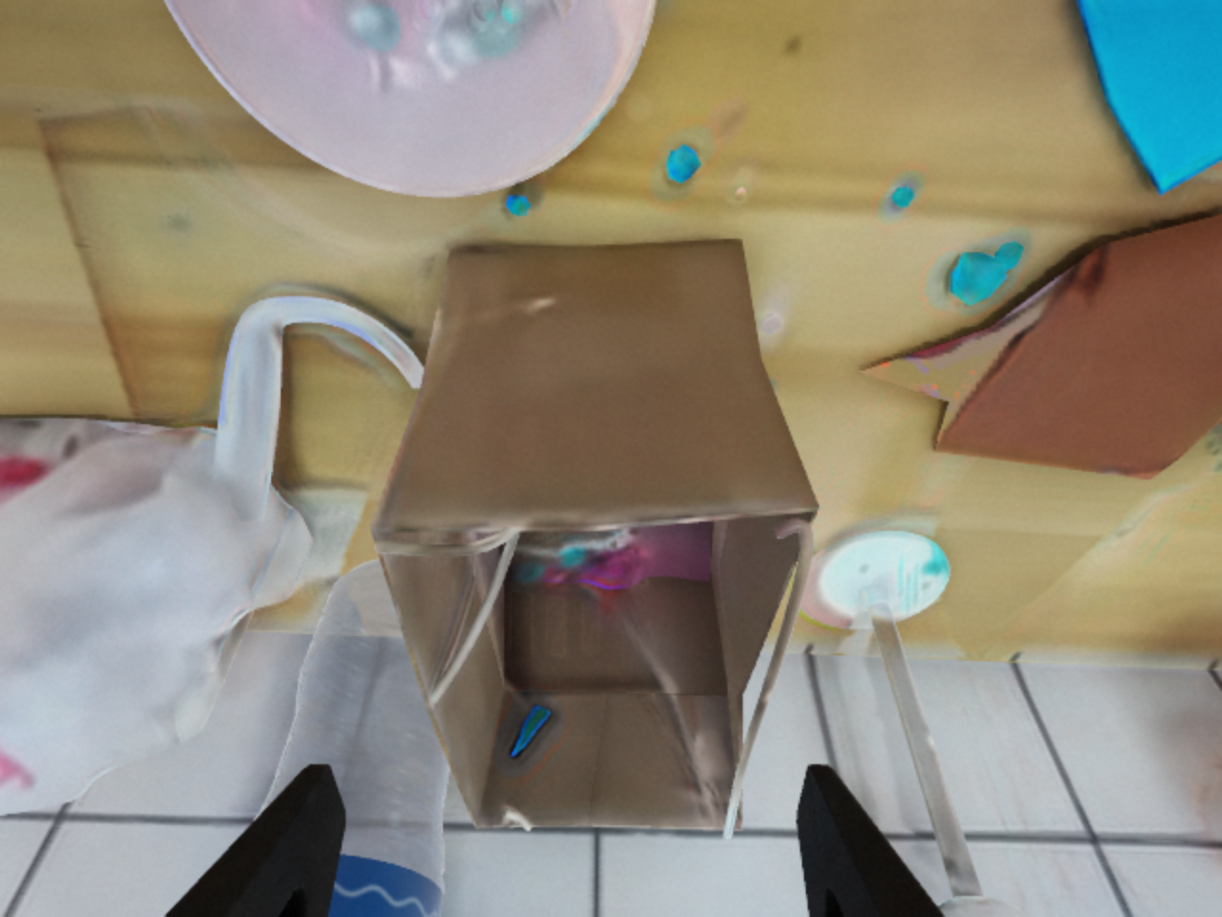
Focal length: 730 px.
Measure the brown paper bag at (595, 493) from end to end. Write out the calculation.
Physical size: about 18.3 cm
Edge pixels: (582, 825), (605, 244)
Size in pixels = sqrt((605 - 582)^2 + (825 - 244)^2) = 581 px
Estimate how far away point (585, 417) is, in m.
0.153
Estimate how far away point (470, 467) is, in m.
0.145
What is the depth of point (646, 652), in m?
0.272
